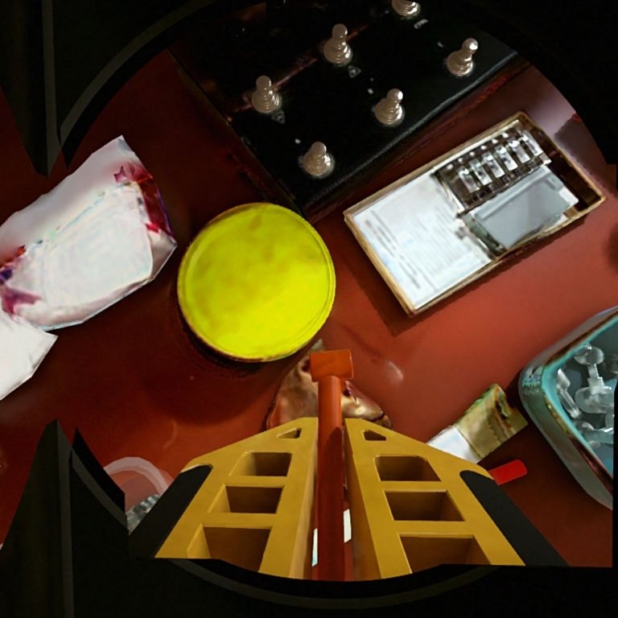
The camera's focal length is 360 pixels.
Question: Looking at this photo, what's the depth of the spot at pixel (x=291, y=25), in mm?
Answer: 245 mm

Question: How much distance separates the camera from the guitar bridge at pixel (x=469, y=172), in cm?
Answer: 24.7 cm

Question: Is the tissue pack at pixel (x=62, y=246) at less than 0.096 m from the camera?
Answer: no

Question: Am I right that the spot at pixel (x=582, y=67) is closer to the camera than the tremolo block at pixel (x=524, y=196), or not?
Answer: yes

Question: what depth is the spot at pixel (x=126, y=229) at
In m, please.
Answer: 0.222 m

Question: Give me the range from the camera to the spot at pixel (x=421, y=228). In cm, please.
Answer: 24.6 cm

